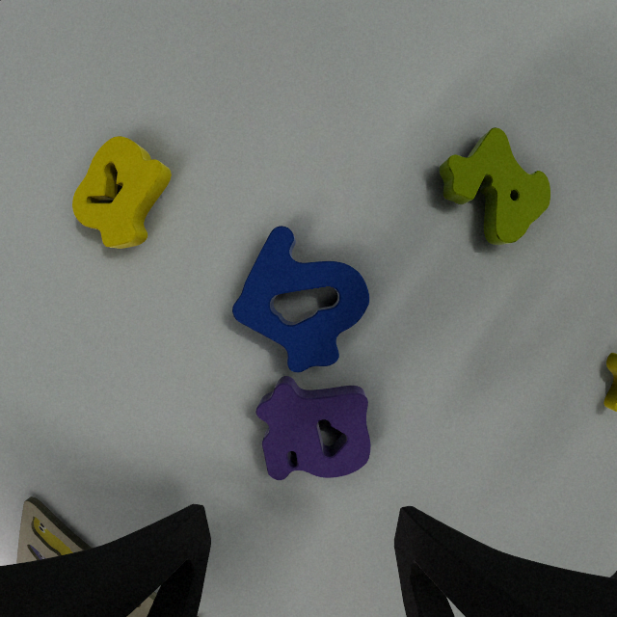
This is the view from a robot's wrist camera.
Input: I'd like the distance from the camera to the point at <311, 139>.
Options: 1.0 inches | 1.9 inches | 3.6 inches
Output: 3.6 inches
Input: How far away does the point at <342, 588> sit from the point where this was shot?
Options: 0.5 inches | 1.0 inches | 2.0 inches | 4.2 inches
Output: 4.2 inches
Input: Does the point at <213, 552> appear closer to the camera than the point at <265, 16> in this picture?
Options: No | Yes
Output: No
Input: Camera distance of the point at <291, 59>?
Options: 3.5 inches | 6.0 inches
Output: 3.5 inches
